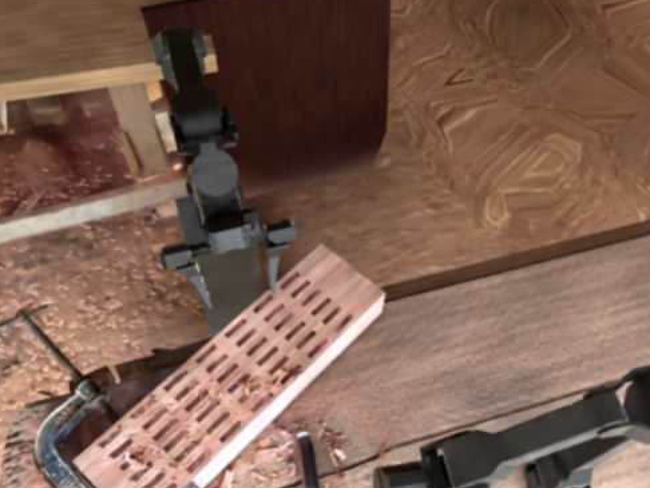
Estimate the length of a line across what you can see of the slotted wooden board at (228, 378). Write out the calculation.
Actual span: about 16.8 cm
Edge pixels: (200, 349), (270, 421)
Span in the image = sqrt((270 - 200)^2 + (421 - 349)^2) = 100 px
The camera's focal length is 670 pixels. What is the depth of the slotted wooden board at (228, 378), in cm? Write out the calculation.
Distance from the camera = focal length * actual span / span in the image = 670 * 16.8 / 100 = 112.6 cm
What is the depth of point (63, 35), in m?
1.68
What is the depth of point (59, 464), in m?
1.08
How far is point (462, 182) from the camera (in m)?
2.32
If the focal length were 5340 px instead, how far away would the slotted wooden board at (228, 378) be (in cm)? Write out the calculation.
Distance from the camera = focal length * actual span / span in the image = 5340 * 16.8 / 100 = 897.1 cm
